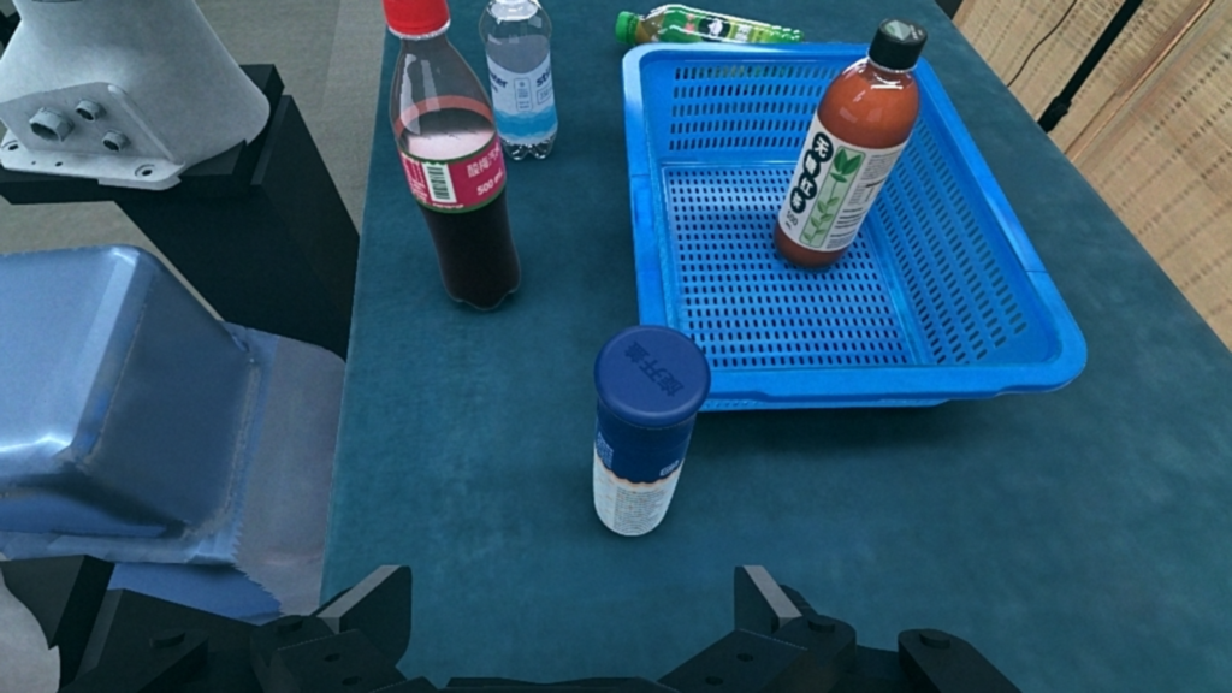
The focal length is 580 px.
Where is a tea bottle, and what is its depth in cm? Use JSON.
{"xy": [852, 135], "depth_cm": 38.9}
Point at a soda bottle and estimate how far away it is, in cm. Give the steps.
Pixel: (477, 230)
Endpoints: (406, 176), (501, 152)
Span in the image = √((501 − 406)² + (176 − 152)²) = 98 px
Real span ≈ 6.1 cm
Distance = focal length × real span ÷ span in the image = 580 × 6.1 ÷ 98 = 36.1 cm
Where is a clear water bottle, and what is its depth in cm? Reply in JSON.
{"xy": [527, 42], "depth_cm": 47.2}
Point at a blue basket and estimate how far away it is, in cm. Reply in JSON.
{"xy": [657, 255], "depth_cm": 37.7}
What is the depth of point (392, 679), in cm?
8.1
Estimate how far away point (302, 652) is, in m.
0.089
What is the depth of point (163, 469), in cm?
45.7
